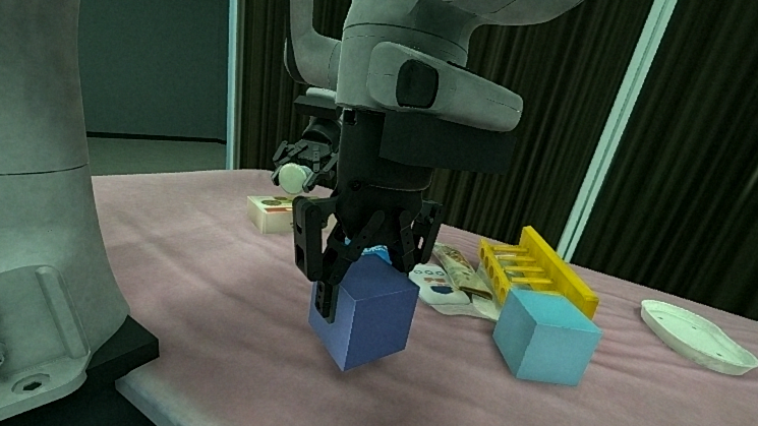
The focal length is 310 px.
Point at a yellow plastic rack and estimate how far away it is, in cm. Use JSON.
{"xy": [558, 281], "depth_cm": 44.2}
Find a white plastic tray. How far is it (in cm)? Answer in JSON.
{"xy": [704, 341], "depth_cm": 47.5}
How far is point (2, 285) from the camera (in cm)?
18.7
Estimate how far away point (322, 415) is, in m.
0.246
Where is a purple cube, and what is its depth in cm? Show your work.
Location: (370, 337)
Edge pixels: (319, 337), (415, 283)
Size in pixels = √((415 - 319)² + (337 - 283)²) = 110 px
Real size ≈ 9.9 cm
Distance from the camera = focal length · real size / size in pixels = 310 · 9.9 / 110 = 27.9 cm
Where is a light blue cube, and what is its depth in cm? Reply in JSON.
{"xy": [547, 325], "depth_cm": 30.7}
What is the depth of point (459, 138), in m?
0.175
